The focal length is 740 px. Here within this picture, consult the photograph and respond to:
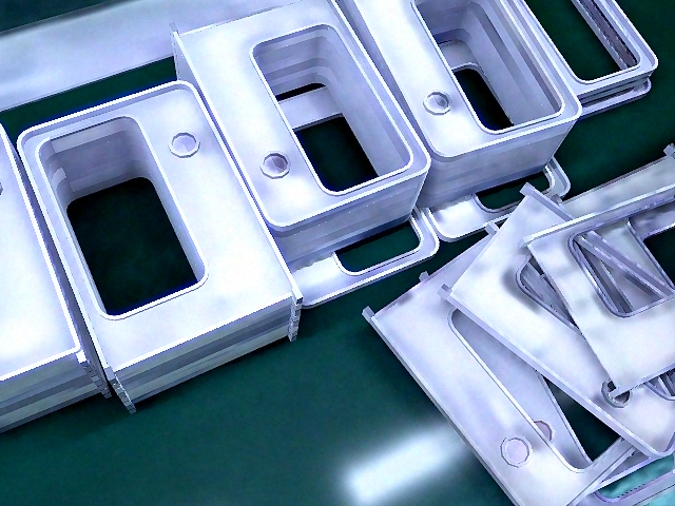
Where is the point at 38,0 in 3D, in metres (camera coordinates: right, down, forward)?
(-0.142, -0.120, 0.350)

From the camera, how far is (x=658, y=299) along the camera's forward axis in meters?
0.29

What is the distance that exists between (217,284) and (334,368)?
0.205 feet

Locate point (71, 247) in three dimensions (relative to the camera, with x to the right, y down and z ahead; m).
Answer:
(-0.089, -0.002, 0.247)

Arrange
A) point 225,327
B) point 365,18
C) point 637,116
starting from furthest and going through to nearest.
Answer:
point 637,116 > point 365,18 > point 225,327

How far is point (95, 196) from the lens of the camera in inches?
11.96

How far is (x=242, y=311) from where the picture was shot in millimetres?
245

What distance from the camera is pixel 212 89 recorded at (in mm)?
281

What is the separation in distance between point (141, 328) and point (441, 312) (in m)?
0.11

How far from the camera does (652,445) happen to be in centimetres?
26.2

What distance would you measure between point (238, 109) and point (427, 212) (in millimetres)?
90

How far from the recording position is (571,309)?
27.6 cm

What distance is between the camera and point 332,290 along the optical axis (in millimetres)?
295

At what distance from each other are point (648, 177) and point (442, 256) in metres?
0.10

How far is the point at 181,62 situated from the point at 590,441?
216mm

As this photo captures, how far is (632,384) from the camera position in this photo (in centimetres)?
26.1

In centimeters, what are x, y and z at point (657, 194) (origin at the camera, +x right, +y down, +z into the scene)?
(13.5, -2.5, 31.0)

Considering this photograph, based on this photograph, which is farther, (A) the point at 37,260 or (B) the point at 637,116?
(B) the point at 637,116

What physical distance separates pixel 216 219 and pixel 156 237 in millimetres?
51

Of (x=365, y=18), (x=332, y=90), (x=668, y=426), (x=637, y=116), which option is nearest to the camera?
(x=668, y=426)

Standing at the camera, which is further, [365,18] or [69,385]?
[365,18]

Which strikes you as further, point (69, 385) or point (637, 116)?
point (637, 116)

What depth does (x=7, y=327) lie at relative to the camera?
0.23 meters
